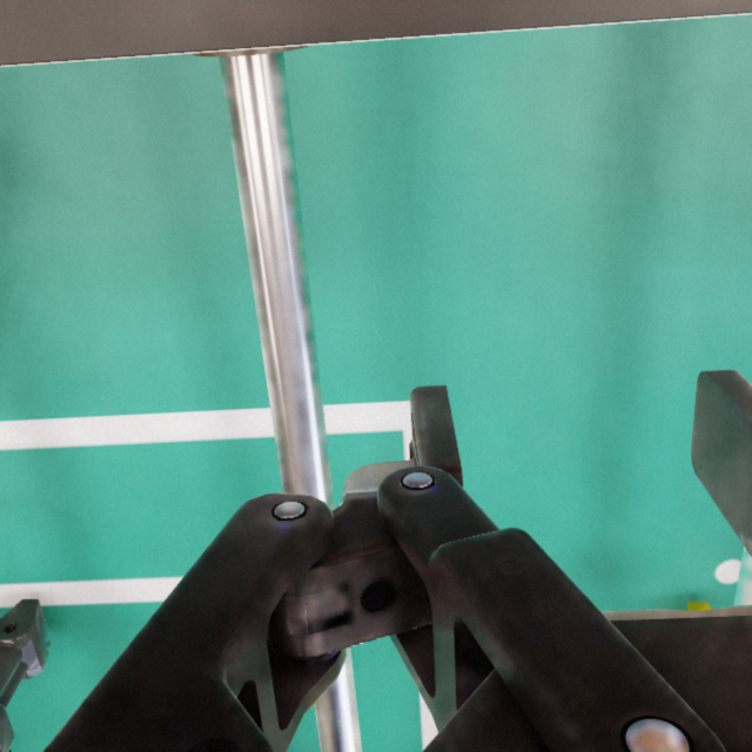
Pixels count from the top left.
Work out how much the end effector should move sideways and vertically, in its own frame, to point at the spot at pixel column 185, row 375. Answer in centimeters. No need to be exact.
Left: 12 centimeters / down: 6 centimeters.

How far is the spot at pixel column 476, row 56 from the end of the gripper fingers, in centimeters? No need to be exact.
About 16 centimeters.

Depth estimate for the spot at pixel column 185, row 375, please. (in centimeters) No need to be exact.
About 34 centimeters.

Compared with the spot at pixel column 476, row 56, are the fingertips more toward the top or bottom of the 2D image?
Bottom.

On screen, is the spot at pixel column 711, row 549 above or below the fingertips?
Below.

